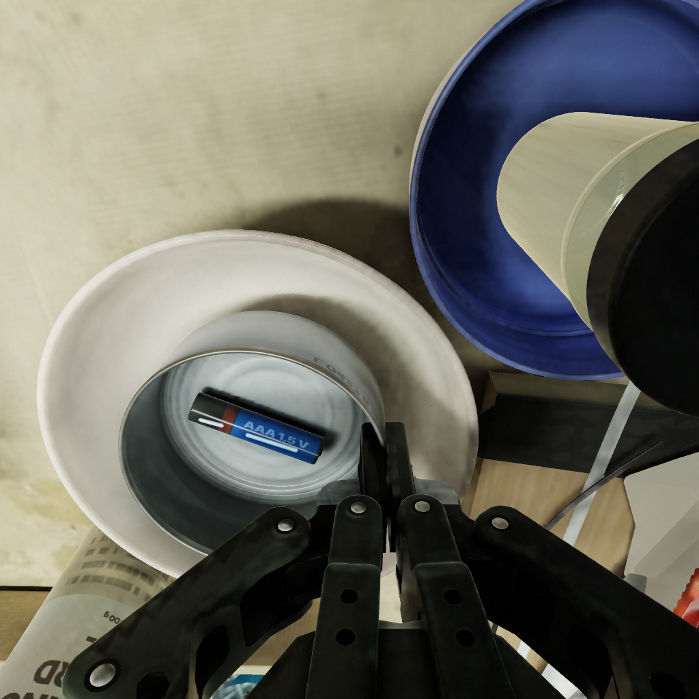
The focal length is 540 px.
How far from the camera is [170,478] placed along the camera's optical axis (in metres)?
0.197

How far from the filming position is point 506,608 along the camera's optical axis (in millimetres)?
136

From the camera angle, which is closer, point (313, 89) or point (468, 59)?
point (468, 59)

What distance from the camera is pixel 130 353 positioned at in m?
0.199

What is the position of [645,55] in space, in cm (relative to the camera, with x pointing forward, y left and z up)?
(16.5, -9.0, 9.0)

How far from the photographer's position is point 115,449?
0.670 ft

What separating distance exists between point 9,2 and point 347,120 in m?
0.111

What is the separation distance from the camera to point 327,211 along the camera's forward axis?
19.2cm

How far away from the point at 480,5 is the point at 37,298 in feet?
0.621

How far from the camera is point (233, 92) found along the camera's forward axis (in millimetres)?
177

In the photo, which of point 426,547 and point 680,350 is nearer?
point 680,350

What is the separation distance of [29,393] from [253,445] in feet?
0.343

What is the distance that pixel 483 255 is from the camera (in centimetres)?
19.4

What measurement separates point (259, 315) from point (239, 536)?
0.074m

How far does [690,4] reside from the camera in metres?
0.143

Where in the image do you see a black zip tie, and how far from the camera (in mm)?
(608,476), 208 mm

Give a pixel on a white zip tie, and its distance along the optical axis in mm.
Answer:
(630, 403), 198 mm

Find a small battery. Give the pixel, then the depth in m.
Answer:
[278,440], 0.191 m

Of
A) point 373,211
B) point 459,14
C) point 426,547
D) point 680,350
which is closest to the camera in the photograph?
point 680,350

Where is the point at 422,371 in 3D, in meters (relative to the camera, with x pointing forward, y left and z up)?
(0.192, -0.026, -0.008)
